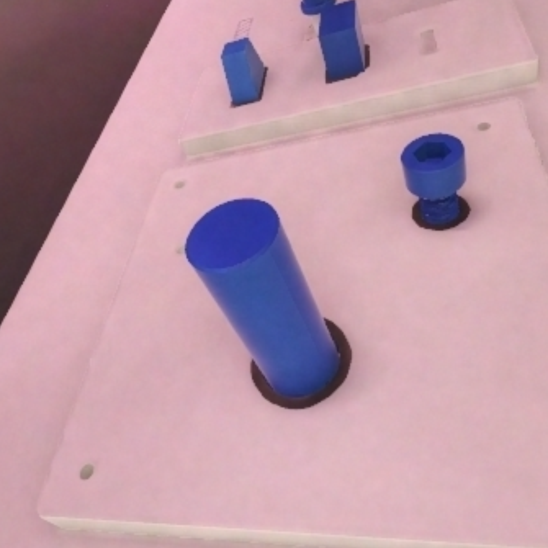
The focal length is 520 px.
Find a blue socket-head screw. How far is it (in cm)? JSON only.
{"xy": [439, 172], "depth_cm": 10.7}
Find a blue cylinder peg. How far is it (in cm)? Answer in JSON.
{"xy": [239, 260], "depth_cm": 7.8}
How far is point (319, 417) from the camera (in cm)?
10.0
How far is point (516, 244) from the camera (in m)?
0.110
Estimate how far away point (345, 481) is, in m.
0.090
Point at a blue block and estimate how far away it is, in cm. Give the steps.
Position in the image: (249, 76)
Endpoints: (237, 40), (252, 99)
Size in pixels = √((252 - 237)² + (99 - 40)²) = 61 px
Physical size ≈ 2.2 cm
Depth = focal length · physical size / size in pixels = 520 · 2.2 / 61 = 18.8 cm
